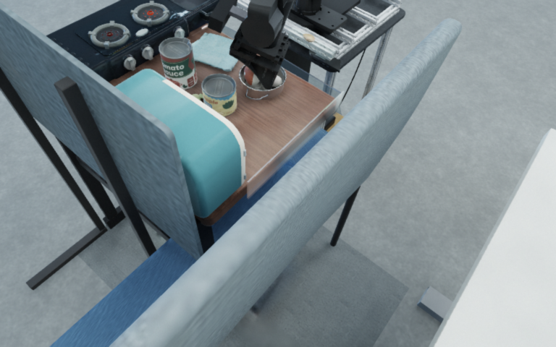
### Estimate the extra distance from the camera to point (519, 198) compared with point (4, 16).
12.5 cm

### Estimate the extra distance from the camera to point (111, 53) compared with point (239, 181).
16.2 cm

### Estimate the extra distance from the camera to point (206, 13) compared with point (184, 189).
39.8 cm

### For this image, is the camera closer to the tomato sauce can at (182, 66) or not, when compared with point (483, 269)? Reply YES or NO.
NO

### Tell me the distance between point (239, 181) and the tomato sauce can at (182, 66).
28.7 cm

